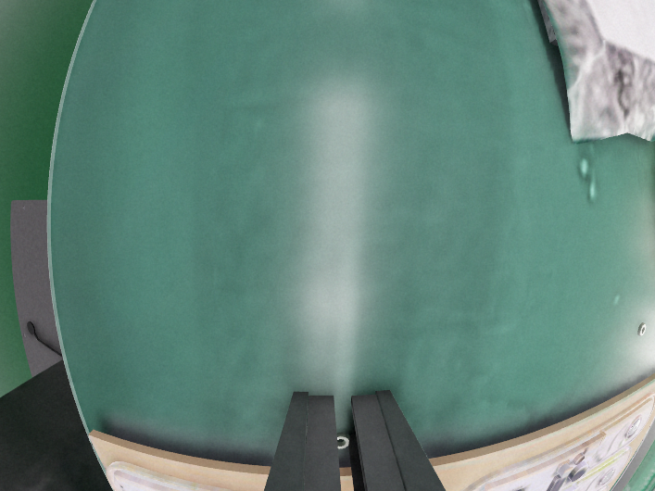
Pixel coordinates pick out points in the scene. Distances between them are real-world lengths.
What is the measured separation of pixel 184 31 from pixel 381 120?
7.0 cm

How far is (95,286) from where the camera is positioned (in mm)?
78

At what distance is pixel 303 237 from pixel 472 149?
5.5 centimetres

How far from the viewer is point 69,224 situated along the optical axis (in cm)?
7.6

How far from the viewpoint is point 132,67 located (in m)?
0.071

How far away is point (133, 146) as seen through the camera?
0.244 feet

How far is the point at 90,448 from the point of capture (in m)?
0.172

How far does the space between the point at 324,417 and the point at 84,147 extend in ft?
0.374

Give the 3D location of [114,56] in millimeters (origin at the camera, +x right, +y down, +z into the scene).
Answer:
(-74, -67, 71)

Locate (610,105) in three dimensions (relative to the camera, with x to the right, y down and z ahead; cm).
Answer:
(10.2, -5.1, 6.4)

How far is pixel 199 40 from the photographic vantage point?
71mm

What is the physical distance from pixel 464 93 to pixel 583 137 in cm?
5.0

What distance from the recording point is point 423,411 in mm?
84

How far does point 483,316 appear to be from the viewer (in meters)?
0.081

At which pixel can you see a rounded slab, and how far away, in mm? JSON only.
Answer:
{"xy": [583, 448], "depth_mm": 73}
